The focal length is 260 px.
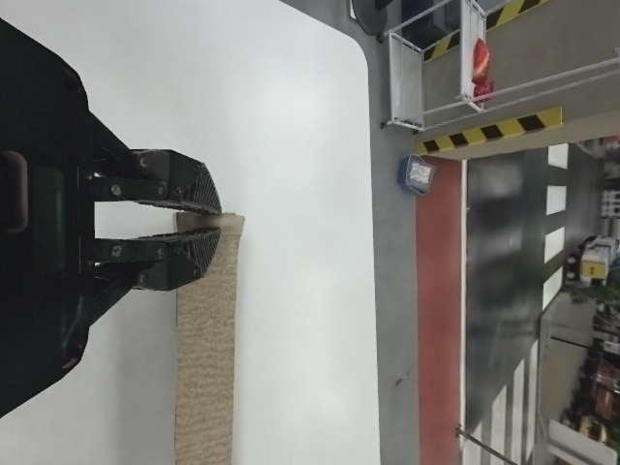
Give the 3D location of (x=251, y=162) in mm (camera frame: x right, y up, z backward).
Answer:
(-67, 80, -293)

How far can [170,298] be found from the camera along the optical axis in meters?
0.249

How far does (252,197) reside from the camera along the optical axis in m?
0.296

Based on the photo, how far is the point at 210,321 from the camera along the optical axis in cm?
21.8

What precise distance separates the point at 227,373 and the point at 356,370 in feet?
0.863

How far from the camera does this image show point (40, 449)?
0.198 metres

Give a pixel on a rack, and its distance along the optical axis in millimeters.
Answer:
(401, 61), 1645 millimeters

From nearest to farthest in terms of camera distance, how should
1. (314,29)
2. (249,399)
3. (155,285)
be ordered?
(155,285)
(249,399)
(314,29)

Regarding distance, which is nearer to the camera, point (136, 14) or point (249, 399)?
point (136, 14)

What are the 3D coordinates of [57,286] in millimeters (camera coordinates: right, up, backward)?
(-61, -13, -62)

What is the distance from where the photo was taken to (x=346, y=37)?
374mm

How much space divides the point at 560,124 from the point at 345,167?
162.3 cm

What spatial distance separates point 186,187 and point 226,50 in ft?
0.705

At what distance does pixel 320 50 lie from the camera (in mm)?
346

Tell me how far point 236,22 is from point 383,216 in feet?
5.167

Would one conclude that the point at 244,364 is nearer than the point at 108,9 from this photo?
No

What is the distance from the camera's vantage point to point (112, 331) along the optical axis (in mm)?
222

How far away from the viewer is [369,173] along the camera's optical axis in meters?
0.419

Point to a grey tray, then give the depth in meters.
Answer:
(421, 186), 1.838 meters
